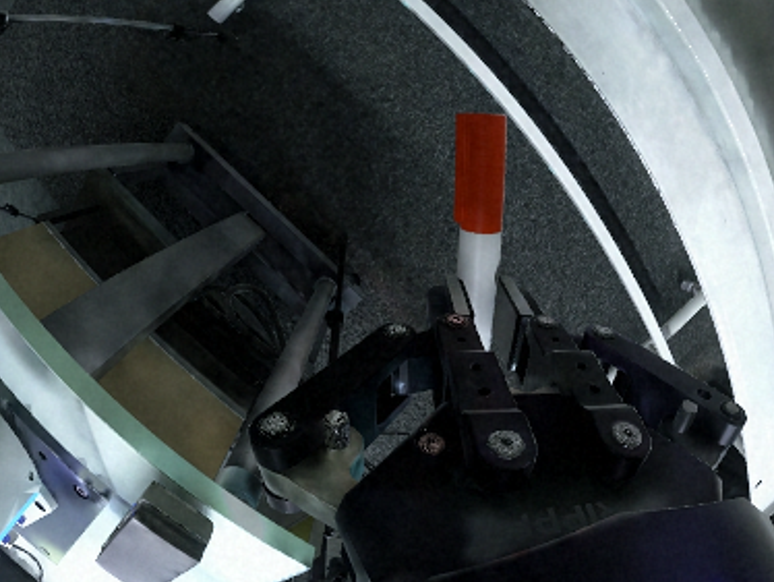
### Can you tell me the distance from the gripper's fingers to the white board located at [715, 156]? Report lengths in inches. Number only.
9.5

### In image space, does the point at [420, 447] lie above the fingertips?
no

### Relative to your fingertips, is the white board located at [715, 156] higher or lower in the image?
higher

